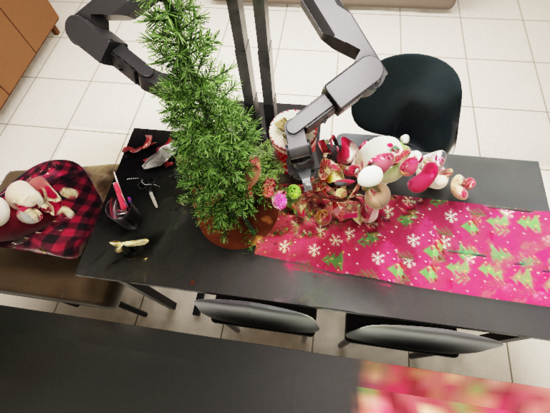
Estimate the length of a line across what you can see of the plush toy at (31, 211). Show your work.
Real size ≈ 19.1 cm
Edge pixels: (20, 180), (38, 230)
Size in the image = √((38 − 20)² + (230 − 180)²) = 53 px
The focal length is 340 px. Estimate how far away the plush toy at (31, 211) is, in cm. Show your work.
Distance from the camera = focal length × real size ÷ size in the image = 340 × 19.1 ÷ 53 = 122.5 cm
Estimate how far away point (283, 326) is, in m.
1.182
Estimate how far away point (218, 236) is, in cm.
116.3
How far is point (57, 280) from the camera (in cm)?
135.7
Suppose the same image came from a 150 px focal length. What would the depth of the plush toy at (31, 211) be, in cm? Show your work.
Distance from the camera = focal length × real size ÷ size in the image = 150 × 19.1 ÷ 53 = 54.1 cm
